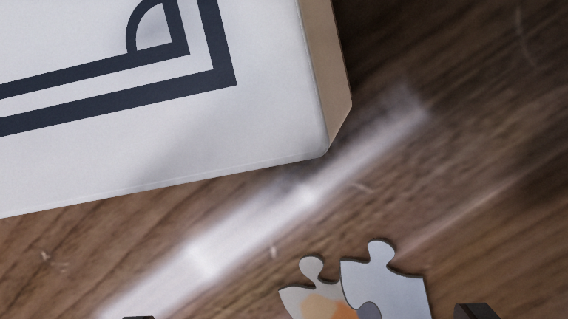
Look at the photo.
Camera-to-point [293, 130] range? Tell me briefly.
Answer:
The estimated depth of point [293, 130] from the camera is 0.118 metres.
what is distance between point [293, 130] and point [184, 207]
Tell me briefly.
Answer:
The segment joining point [293, 130] and point [184, 207] has a length of 0.109 metres.
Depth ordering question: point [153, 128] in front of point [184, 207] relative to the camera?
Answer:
yes
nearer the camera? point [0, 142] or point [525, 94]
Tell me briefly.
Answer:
From the camera's viewpoint, the closer of point [0, 142] and point [525, 94] is point [0, 142].
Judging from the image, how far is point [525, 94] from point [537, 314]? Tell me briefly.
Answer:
The estimated distance from point [537, 314] to point [525, 94] is 0.076 metres.
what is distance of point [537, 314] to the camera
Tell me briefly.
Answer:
Measured from the camera, point [537, 314] is 0.201 metres away.
